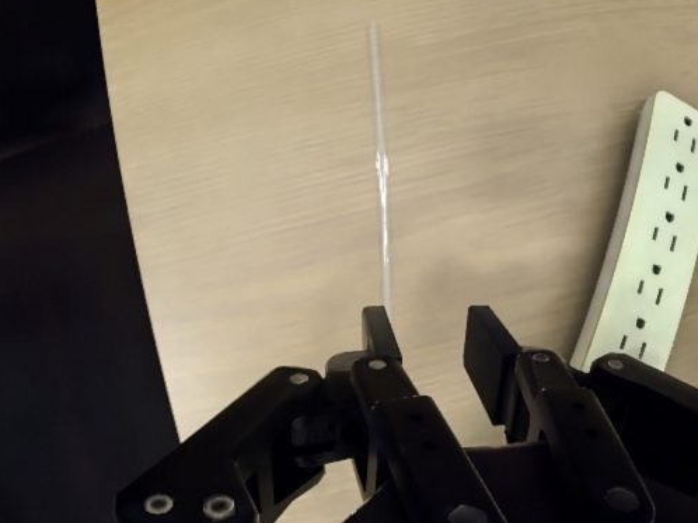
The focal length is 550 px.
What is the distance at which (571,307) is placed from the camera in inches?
10.93

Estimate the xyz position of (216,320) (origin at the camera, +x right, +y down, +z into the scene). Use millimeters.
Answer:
(-66, 29, 268)

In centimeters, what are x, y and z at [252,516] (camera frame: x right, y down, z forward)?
(-1.4, 3.9, 7.7)

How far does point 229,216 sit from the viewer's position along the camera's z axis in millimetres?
273

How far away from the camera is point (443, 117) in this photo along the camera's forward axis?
282 millimetres

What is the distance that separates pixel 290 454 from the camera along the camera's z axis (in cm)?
11.9

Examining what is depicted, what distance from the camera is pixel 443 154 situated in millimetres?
281

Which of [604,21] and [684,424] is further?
[604,21]

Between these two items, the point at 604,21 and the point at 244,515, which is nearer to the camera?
the point at 244,515

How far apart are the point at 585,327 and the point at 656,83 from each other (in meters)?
0.158

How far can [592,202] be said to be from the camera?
0.283m

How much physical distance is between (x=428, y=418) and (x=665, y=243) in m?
0.223

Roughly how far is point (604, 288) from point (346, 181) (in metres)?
0.141

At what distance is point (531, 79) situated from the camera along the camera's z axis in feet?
0.942

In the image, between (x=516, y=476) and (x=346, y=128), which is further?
(x=346, y=128)

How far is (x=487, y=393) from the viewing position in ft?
0.487

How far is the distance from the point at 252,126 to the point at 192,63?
5.1 centimetres

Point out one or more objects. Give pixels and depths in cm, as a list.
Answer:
- white power strip (648, 278): 25.4 cm
- clear straw (384, 202): 26.7 cm
